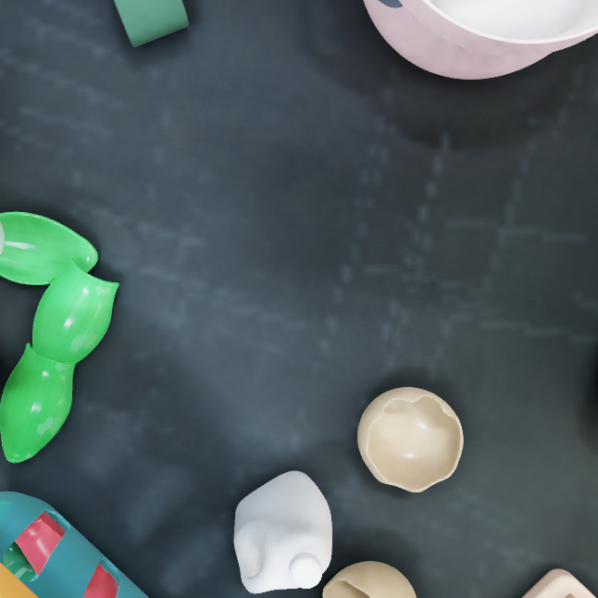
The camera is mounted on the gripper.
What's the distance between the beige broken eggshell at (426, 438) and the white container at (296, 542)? About 91 millimeters.
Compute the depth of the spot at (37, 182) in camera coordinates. Its depth is about 243 millimeters.
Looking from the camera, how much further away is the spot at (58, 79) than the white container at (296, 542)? It's 43 millimeters farther away.
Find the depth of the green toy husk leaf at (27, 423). Estimated at 237 millimeters.
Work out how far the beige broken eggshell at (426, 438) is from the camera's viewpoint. The camera is 261 millimeters from the beige broken eggshell at (426, 438).
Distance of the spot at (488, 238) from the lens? I'd estimate 264 millimeters.
